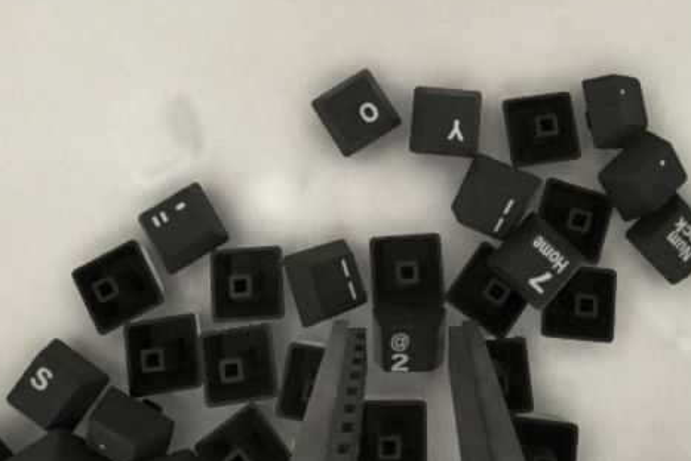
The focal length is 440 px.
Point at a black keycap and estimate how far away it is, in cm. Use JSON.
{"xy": [408, 326], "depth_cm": 10.4}
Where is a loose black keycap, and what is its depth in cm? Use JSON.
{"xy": [541, 248], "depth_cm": 10.7}
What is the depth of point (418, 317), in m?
0.106
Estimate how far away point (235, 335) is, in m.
0.117
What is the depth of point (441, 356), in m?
0.112
